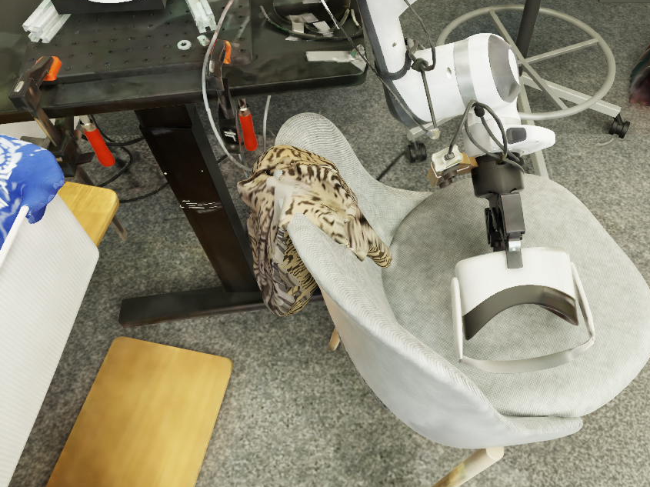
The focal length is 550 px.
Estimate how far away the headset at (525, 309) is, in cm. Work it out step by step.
Actual size ≈ 19.5 cm
Edge pixels: (453, 320), (587, 300)
Size in pixels = sqrt((587 - 453)^2 + (320 - 300)^2) = 135 px
Distance from the camera = focal length * actual size / size in pixels = 550 * 19.5 / 135 = 79.4 cm
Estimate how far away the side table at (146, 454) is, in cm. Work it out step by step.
Actual size ≈ 30.8 cm
Edge pixels: (71, 430), (199, 471)
Size in pixels = sqrt((199 - 71)^2 + (471 - 430)^2) = 134 px
Distance from the camera = focal length * actual size / size in pixels = 550 * 30.8 / 134 = 126.4 cm
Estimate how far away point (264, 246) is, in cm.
61.9
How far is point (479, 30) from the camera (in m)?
2.080
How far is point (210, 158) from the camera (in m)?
0.989
